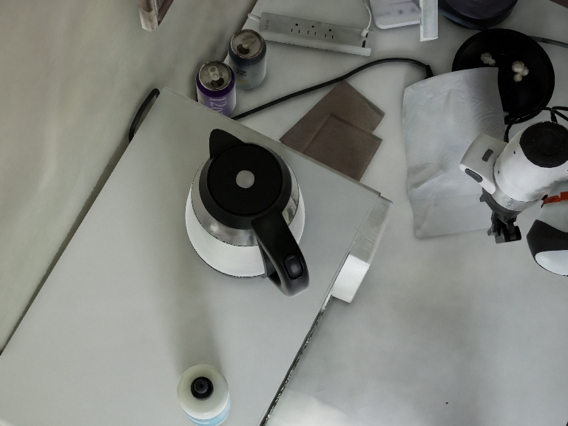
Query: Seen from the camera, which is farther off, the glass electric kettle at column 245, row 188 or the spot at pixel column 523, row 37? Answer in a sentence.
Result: In terms of distance to the camera, between the glass electric kettle at column 245, row 188 and the spot at pixel column 523, row 37 the larger belongs to the spot at pixel column 523, row 37.
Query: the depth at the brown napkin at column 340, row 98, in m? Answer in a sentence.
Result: From where the picture was taken, the brown napkin at column 340, row 98 is about 1.90m away.
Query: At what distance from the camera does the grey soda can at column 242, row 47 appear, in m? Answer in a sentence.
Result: The depth of the grey soda can at column 242, row 47 is 1.80m.
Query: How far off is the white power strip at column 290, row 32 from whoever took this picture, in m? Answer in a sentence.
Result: The depth of the white power strip at column 290, row 32 is 1.89m.
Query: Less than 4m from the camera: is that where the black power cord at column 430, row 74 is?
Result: yes
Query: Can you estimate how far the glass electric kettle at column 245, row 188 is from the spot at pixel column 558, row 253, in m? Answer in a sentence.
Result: Measured point to point, the spot at pixel column 558, row 253 and the glass electric kettle at column 245, row 188 are 0.46m apart.
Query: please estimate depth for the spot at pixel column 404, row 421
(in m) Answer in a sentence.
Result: In this image, the depth of the spot at pixel column 404, row 421 is roughly 1.74m.
